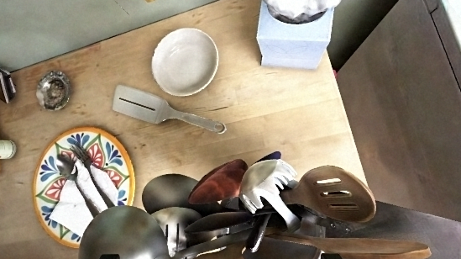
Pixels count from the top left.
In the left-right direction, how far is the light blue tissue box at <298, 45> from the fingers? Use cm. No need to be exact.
Right: 13 centimetres.
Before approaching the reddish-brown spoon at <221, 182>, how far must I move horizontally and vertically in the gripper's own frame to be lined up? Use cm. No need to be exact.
Right: 1 centimetre, down: 3 centimetres.
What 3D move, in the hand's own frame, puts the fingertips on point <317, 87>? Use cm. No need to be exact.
Move 21 centimetres to the right, 4 centimetres up and 39 centimetres forward.
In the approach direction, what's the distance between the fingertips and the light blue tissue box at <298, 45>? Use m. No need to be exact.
0.31 metres.
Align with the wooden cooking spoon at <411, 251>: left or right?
Right.
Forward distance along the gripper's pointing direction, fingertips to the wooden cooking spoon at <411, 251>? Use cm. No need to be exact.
5 centimetres.
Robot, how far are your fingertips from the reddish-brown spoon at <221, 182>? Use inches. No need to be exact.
5 inches.
